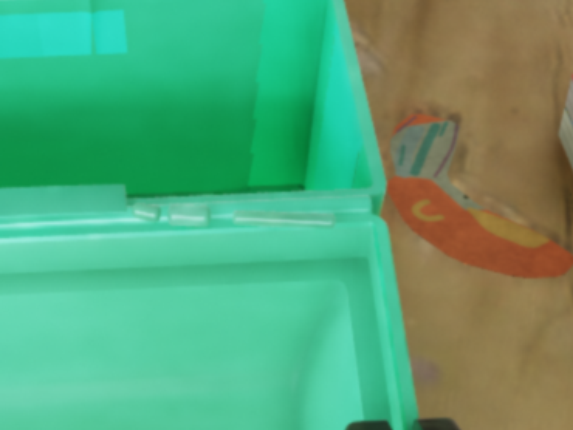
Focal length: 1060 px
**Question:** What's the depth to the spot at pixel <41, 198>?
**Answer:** 18.7 centimeters

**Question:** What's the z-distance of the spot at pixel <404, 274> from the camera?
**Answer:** 26.3 centimeters

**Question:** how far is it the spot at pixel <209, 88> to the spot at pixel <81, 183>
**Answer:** 4.4 centimeters

